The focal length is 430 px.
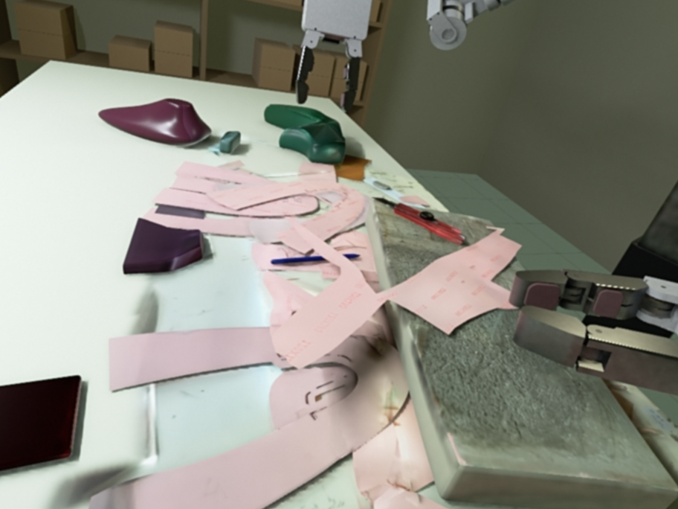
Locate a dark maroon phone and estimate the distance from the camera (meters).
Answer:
(19, 409), 0.337 meters

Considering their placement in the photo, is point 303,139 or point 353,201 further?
point 303,139

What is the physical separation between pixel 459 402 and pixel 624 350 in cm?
13.8

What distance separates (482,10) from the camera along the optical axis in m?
1.033

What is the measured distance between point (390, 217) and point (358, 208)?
0.124 meters

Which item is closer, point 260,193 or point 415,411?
point 415,411

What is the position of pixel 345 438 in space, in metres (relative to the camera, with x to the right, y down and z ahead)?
(0.005, 0.162, 0.379)

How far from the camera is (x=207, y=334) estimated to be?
1.490 feet

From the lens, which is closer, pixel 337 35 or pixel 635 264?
pixel 635 264

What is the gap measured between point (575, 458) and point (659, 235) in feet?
2.122

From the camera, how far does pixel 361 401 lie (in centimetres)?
41.7

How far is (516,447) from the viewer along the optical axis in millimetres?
349

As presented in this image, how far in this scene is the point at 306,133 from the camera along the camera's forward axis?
98.4 cm

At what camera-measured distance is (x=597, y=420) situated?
0.395 m

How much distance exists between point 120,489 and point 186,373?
0.373ft

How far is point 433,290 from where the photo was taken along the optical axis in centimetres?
52.3

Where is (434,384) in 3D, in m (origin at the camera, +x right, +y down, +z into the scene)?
(0.088, 0.120, 0.400)

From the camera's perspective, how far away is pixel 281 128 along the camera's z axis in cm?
115.8

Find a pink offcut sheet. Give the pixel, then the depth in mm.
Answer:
[301, 339], 405 mm
